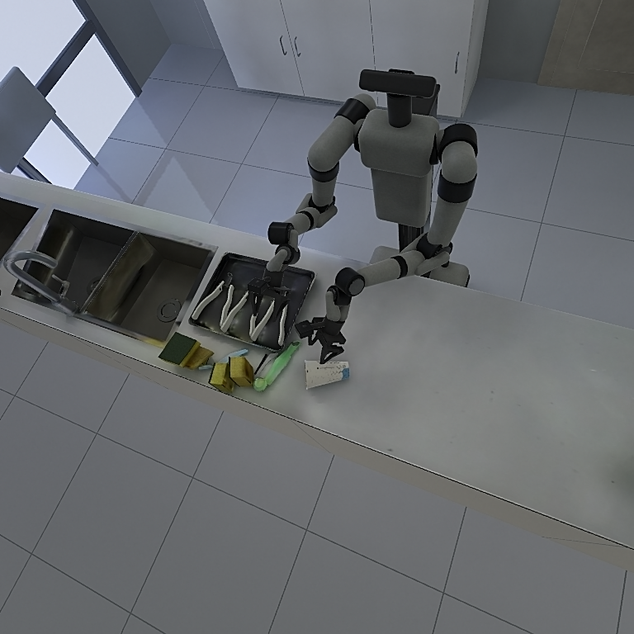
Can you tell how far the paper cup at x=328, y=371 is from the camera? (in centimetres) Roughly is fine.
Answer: Roughly 137 centimeters from the viewpoint.
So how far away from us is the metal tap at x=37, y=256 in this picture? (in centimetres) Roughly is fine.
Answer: Estimated at 141 centimeters.
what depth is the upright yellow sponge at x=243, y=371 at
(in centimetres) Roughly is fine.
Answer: Close to 138 centimeters.
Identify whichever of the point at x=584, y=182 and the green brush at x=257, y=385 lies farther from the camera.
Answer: The point at x=584, y=182 is the farther one.
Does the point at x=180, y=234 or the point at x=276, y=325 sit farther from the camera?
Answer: That would be the point at x=180, y=234.
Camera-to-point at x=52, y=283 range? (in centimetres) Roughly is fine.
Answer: The point at x=52, y=283 sits about 196 centimeters away.
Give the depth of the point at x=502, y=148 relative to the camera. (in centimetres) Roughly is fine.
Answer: Somewhere near 262 centimeters.
